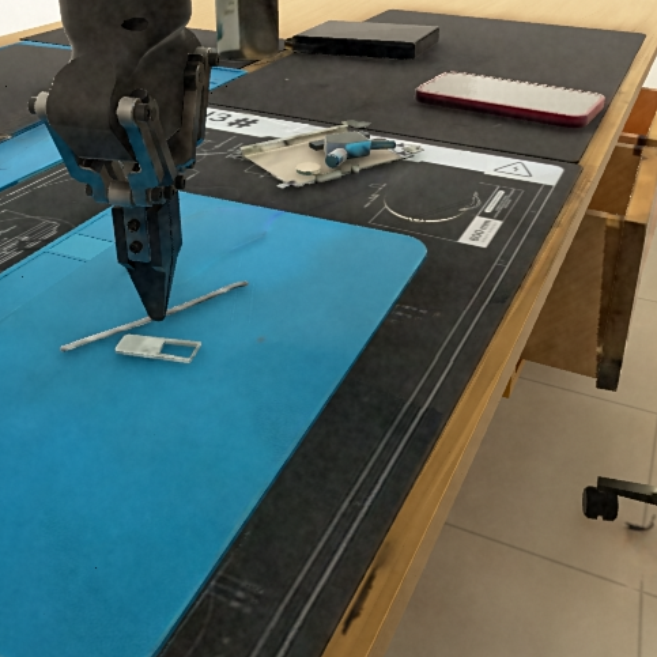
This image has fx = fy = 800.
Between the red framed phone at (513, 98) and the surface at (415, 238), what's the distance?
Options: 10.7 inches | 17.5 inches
10.7 inches
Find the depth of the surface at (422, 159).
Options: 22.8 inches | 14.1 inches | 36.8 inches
22.8 inches
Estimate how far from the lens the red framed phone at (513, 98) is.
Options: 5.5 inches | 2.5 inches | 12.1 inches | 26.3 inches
26.3 inches
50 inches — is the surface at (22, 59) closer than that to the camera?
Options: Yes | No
Yes
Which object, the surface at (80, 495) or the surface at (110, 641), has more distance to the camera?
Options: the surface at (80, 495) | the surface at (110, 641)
the surface at (80, 495)
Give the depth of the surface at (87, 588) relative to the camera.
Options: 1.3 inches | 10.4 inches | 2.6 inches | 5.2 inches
10.4 inches
